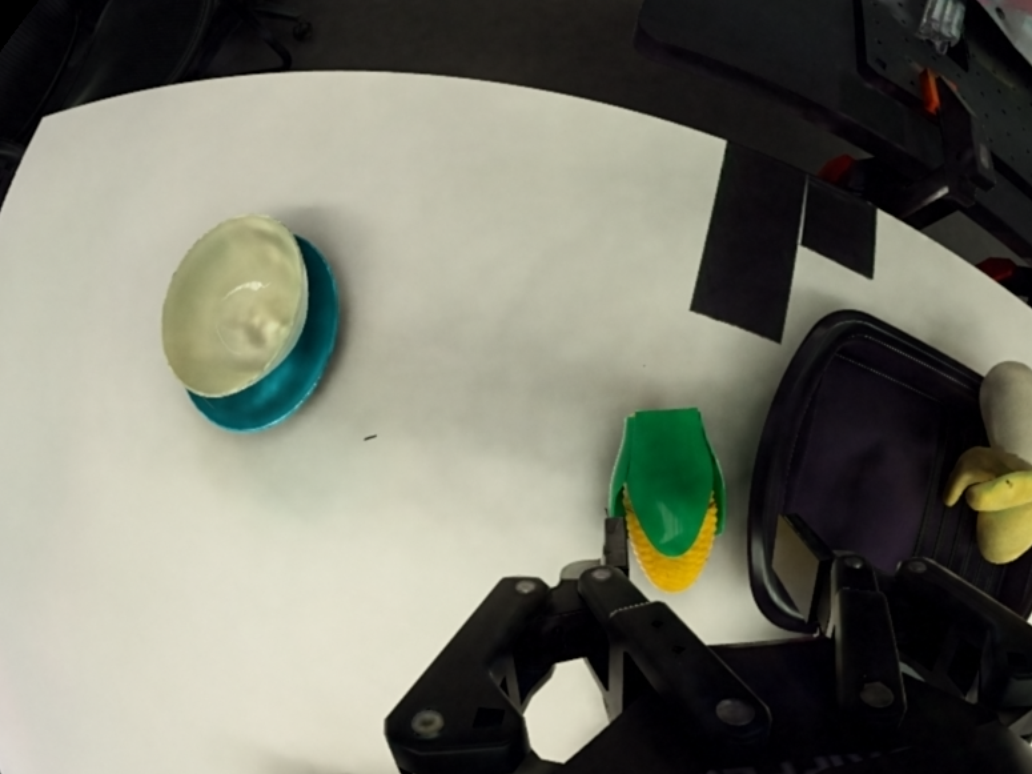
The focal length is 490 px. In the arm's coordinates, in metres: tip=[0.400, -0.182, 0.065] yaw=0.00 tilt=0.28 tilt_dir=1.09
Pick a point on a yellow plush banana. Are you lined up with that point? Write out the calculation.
Yellow plush banana: pixel (1030, 473)
Going straight down, the gripper lands at: (687, 529)
Error right in the image: about 0.171 m
Error up in the image: about 0.018 m
Image right, in the arm's axes = (cos(yaw), sin(yaw)) = (cos(0.00), sin(0.00)) = (1.000, 0.000)
Image up, in the arm's axes = (-sin(yaw), cos(yaw)) = (0.000, 1.000)
Move = error right * image right + error up * image up = 0.171 * (1.000, 0.000) + 0.018 * (0.000, 1.000) = (0.171, 0.018) m
Goal = tip + move = (0.400, -0.182) + (0.171, 0.018) = (0.571, -0.164) m
Length of the move = sqrt(0.171^2 + 0.018^2) = 0.172 m
Lined up (within 0.02 m)? 0.172 >= 0.02, so no
